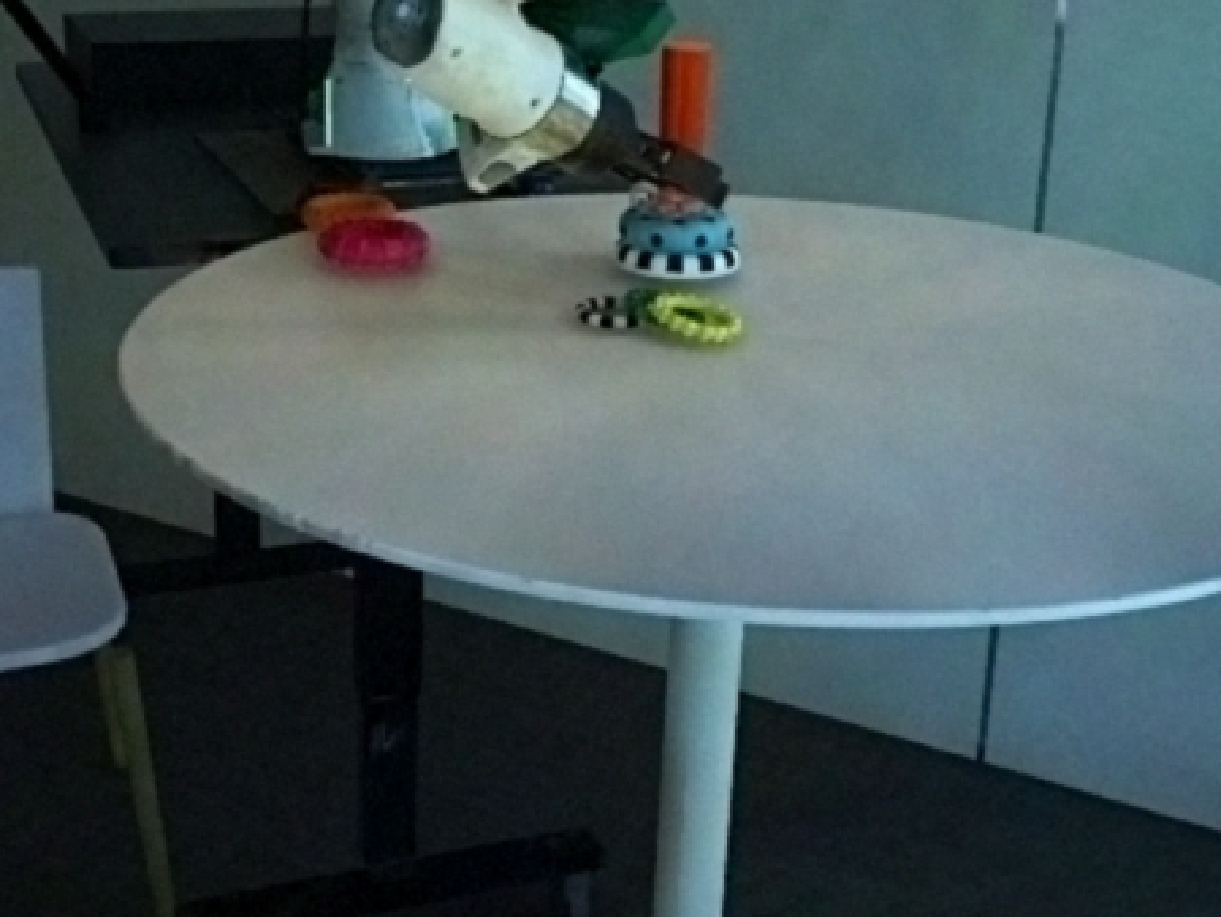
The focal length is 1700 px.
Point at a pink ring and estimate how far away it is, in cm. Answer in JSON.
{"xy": [394, 250], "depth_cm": 143.5}
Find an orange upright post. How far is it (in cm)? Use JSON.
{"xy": [679, 69], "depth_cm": 138.8}
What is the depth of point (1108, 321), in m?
1.327
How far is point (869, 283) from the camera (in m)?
1.422
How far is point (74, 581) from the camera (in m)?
2.233
